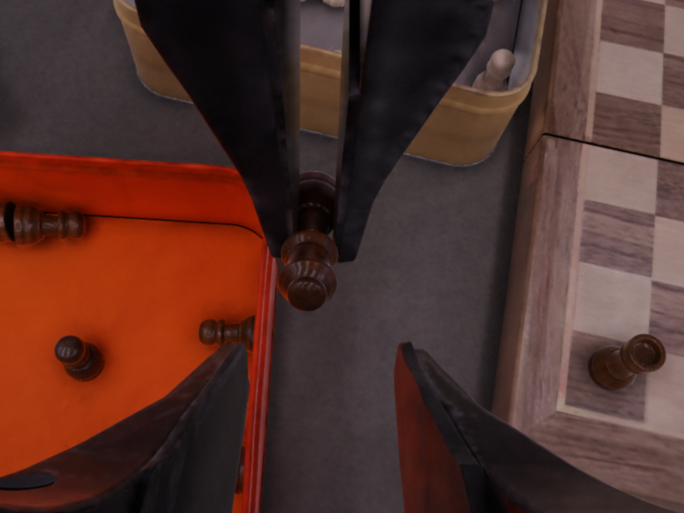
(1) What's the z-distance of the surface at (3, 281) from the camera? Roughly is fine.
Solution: Approx. 29 centimeters
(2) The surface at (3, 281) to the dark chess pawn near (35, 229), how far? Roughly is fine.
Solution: Approx. 3 centimeters
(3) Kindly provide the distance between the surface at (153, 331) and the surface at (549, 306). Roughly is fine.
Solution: Approx. 16 centimeters
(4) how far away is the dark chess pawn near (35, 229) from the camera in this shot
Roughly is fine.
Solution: Approx. 28 centimeters
